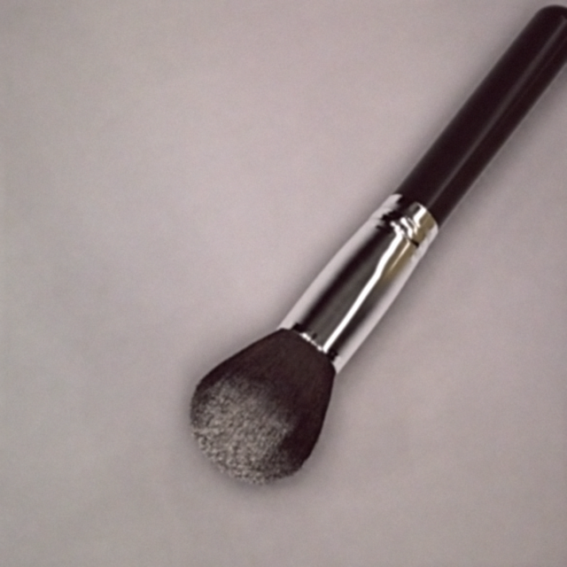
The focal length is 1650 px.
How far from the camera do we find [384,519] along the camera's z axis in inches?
17.24

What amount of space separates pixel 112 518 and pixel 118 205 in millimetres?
85

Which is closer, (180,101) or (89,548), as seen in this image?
(89,548)

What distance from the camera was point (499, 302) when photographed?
1.503ft

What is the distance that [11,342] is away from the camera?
437mm

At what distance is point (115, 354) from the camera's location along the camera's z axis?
0.440 meters

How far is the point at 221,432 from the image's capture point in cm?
41.8

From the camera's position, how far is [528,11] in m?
0.483

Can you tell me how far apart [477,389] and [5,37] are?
0.162m

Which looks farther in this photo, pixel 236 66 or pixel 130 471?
pixel 236 66

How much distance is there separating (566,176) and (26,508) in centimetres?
17.7

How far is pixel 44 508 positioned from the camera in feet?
1.399

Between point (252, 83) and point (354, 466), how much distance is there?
111 millimetres

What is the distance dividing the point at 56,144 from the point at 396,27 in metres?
0.104

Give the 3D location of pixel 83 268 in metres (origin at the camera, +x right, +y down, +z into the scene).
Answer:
(-0.054, -0.004, 0.444)

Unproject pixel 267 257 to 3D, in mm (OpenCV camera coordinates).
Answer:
(-4, -7, 452)

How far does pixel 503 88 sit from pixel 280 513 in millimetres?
132

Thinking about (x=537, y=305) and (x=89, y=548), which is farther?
(x=537, y=305)

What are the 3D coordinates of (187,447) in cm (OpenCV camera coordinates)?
(-2.5, 4.3, 43.6)

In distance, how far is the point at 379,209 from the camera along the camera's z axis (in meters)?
0.447

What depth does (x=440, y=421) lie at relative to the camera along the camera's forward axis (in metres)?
0.447
